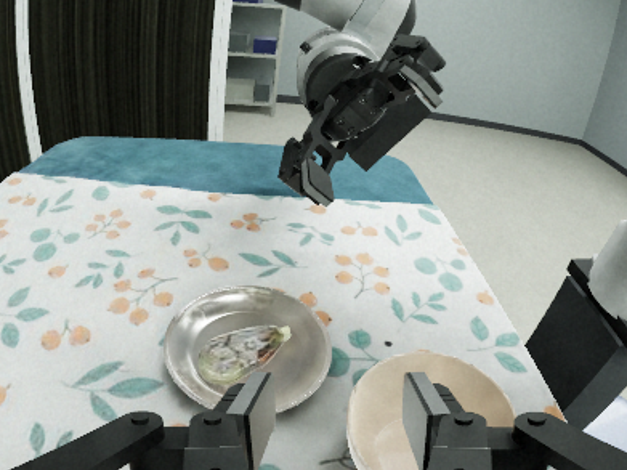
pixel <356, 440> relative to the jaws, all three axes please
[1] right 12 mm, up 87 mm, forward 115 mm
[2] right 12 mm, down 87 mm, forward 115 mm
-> 2
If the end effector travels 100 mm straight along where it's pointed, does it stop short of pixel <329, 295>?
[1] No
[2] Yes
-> 2
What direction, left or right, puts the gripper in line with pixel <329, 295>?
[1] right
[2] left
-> 2
